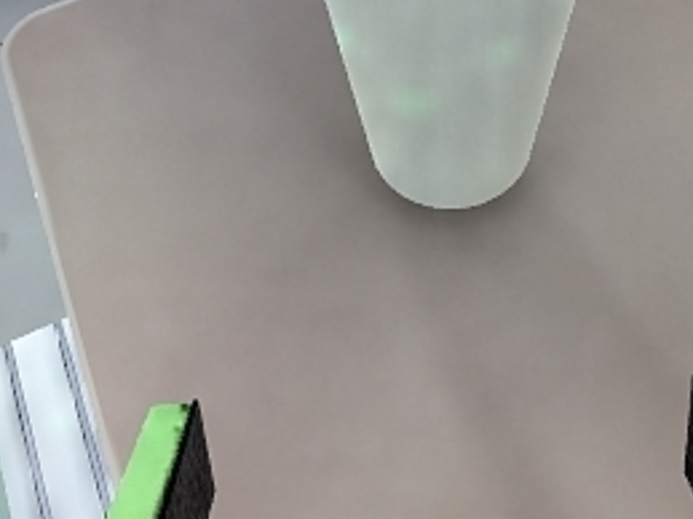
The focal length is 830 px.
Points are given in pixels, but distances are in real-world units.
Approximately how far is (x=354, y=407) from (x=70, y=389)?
0.236 m

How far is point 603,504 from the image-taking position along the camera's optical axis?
272 mm

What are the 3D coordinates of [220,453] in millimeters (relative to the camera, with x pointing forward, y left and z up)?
(293, 43, -66)

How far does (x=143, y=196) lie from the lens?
0.344 meters

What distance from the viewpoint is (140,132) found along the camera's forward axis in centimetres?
35.9

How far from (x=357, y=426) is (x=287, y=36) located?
0.183m

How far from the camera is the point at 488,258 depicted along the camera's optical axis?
1.030 feet

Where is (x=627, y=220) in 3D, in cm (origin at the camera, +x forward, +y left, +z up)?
(31.4, -10.8, 1.5)

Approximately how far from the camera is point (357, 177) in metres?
0.336

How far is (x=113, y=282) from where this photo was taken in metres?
0.328

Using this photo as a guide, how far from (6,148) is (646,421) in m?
1.442

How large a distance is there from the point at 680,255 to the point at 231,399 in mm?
173

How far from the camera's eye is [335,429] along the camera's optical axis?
0.959 ft

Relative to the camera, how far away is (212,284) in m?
0.322

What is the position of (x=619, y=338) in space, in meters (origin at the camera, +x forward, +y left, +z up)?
(0.295, -0.097, -0.027)

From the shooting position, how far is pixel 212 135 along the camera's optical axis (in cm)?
35.4
